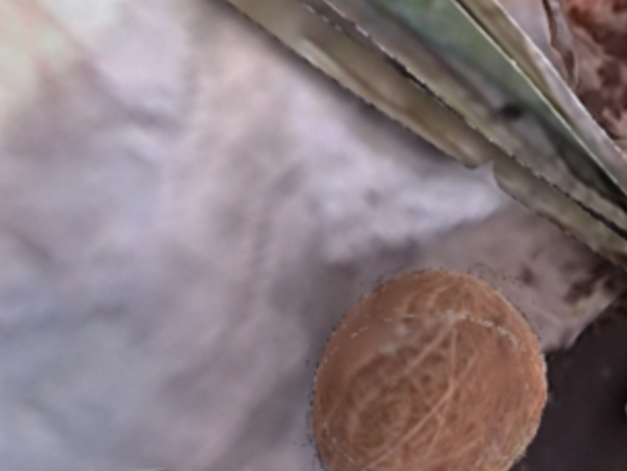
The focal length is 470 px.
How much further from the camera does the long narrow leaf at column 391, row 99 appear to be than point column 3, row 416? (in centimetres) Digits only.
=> 3.3
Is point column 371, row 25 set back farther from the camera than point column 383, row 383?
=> yes
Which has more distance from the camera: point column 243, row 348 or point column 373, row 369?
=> point column 243, row 348
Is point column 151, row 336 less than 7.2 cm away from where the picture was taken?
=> no
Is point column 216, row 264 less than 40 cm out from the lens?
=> yes
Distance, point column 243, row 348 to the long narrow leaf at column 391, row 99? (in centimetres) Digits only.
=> 11.6
